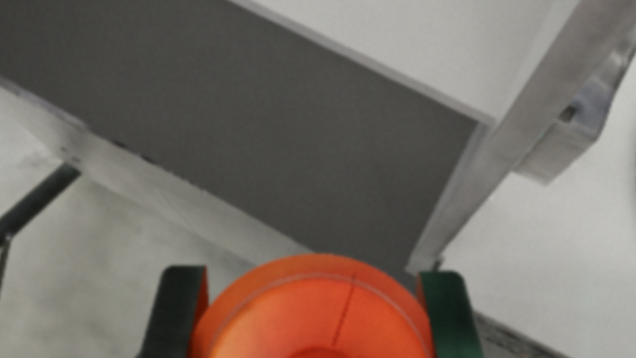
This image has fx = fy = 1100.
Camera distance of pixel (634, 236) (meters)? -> Approximately 0.427 meters.
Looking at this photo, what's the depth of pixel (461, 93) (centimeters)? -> Roughly 27.2 centimeters.
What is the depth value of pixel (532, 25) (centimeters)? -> That's 27.5 centimeters.
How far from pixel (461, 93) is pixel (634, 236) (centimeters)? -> I get 18.4 centimeters.
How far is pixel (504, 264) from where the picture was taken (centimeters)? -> I'd estimate 42.6 centimeters.
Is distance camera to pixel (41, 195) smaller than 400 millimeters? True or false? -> False.
